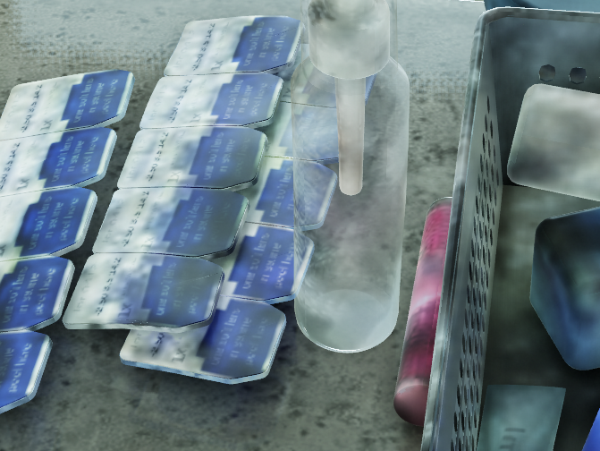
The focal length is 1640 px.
The small clear bottle at [363, 232] sits 0.417 meters from the camera.
The small teal tube at [519, 414] appears at a camera distance of 0.423 meters.
Weighing the spot at pixel [28, 306] against the spot at pixel [46, 75] for camera distance, the nearer is the spot at pixel [28, 306].
The camera sees the spot at pixel [57, 13] at a depth of 0.576 meters.
The camera sees the spot at pixel [159, 7] at a depth of 0.577 meters.
